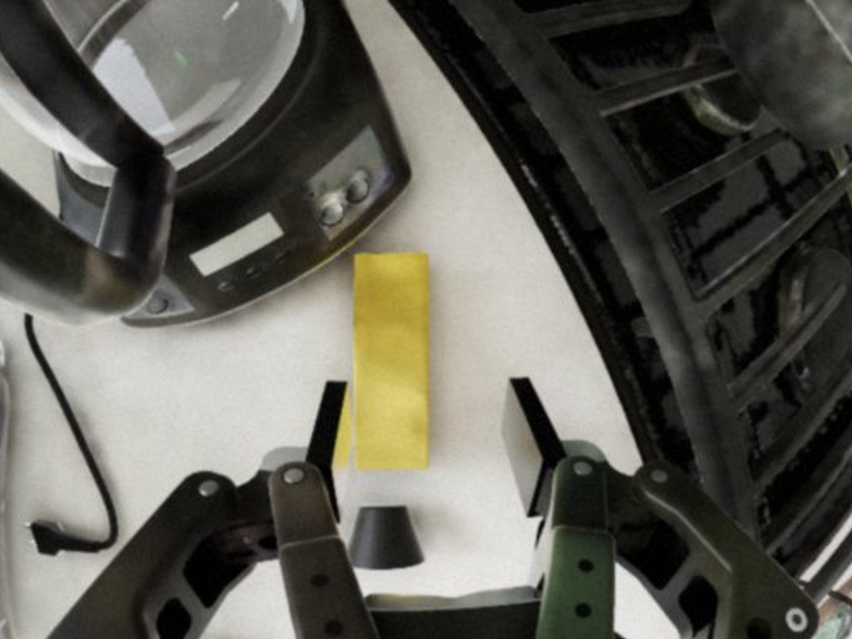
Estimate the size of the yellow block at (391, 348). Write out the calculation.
Actual size ≈ 8.3 cm
Edges: (391, 252), (391, 469)
Apparent size = 469 - 252 = 217 px
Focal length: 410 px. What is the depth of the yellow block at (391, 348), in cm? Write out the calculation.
Distance = focal length × actual size / apparent size = 410 × 8.3 / 217 = 15.7 cm
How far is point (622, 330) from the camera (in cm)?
18.5
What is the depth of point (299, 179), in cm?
14.2
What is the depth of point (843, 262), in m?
0.19
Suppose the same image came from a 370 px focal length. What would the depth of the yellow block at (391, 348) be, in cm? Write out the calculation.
Distance = focal length × actual size / apparent size = 370 × 8.3 / 217 = 14.2 cm
